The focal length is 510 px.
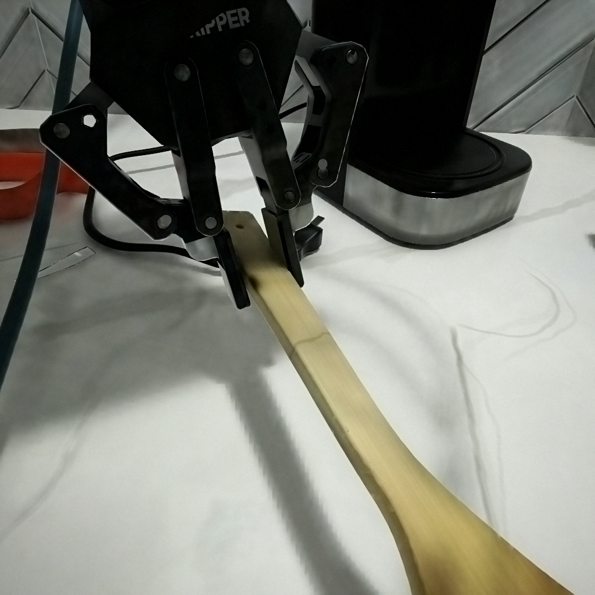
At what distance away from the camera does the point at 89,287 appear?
1.104 feet

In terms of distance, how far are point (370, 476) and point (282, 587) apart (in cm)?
7.9

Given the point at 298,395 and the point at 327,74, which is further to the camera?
the point at 298,395

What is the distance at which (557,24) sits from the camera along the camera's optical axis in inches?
20.47

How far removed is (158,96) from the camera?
189mm

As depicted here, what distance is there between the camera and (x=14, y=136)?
0.450m

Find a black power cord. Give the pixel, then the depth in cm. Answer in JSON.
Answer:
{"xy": [133, 248], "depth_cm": 36.0}

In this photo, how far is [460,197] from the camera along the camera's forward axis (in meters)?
0.361

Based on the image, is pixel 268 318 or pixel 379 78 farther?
pixel 379 78

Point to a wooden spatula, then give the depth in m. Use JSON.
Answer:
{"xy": [451, 558], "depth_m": 0.128}

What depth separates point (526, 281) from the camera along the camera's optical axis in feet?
1.169

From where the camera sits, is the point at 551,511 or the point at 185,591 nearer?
the point at 185,591

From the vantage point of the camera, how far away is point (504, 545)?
135 mm

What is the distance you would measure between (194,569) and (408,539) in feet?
0.346

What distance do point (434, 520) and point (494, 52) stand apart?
54.4 centimetres

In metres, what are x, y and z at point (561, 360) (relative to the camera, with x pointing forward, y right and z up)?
(0.295, 0.153, -0.037)

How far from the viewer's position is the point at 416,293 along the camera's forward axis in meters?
0.342

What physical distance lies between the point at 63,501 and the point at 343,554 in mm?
121

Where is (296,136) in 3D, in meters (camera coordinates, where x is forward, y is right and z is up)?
(0.564, -0.002, 0.180)
